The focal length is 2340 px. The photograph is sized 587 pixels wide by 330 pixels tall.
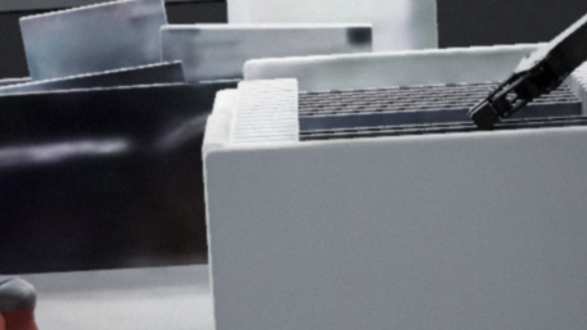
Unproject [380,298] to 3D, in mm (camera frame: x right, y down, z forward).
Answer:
(60, 91, 1601)

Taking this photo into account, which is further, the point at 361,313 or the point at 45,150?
the point at 45,150

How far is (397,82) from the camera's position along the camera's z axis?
7.070 feet

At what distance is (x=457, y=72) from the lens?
2.15 m

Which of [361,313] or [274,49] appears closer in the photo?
[361,313]

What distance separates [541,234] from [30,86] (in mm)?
994

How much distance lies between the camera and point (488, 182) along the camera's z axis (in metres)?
1.59

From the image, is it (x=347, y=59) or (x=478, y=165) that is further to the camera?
(x=347, y=59)

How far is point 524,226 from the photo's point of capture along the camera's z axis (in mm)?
1593

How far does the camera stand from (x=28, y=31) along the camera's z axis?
2.48 metres

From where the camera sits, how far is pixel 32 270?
248.9cm

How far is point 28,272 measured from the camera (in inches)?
98.02

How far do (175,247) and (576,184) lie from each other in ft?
3.13

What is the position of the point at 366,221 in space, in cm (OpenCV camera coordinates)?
(5.0, 3.8, 159.3)

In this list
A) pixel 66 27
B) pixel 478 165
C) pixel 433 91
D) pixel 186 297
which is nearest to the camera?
pixel 478 165

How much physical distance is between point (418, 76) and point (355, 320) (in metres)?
0.59

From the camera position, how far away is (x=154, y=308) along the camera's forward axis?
2.29 meters

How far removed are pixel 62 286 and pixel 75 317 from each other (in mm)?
152

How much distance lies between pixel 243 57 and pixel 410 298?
908mm

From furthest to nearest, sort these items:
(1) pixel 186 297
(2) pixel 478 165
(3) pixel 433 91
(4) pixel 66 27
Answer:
(4) pixel 66 27 > (1) pixel 186 297 > (3) pixel 433 91 > (2) pixel 478 165

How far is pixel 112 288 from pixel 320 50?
336 mm

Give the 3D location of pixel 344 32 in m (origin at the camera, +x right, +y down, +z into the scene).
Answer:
(0.054, -0.139, 2.466)

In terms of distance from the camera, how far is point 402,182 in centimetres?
158.8
